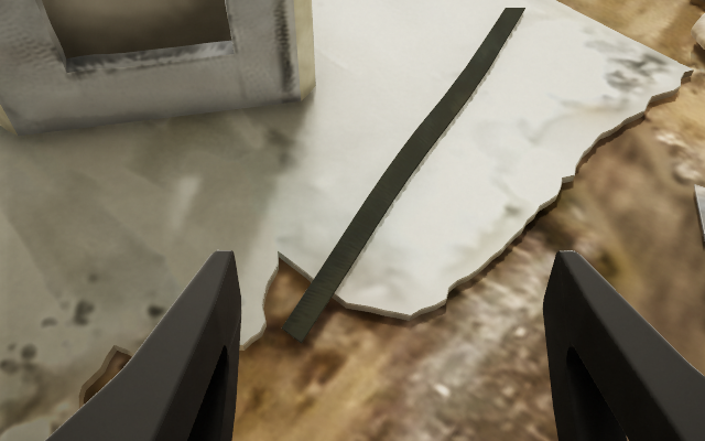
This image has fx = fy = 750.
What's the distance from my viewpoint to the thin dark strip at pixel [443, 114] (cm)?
24.3 cm.
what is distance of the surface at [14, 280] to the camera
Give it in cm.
21.0 cm.
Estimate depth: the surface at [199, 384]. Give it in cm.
9.6 cm.
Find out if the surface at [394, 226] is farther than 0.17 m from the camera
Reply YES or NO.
YES.
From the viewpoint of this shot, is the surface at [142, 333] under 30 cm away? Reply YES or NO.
YES.
